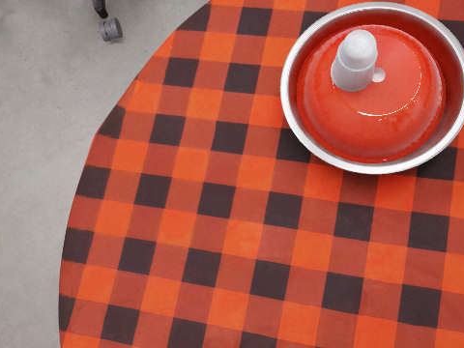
Find the distance between the light grey shaker at [362, 48] and the red bowl at [323, 107].
A: 4 centimeters
B: 2 centimeters
C: 6 centimeters
D: 10 centimeters

D

Is the breadth of the light grey shaker smaller than 5.6 centimeters?
A: Yes
B: No

A

i need the depth for the red bowl at [323, 107]
A: 57 centimeters
B: 28 centimeters

A

Pick the nearer of the silver bowl at [449, 125] and the light grey shaker.
A: the light grey shaker
B: the silver bowl

A

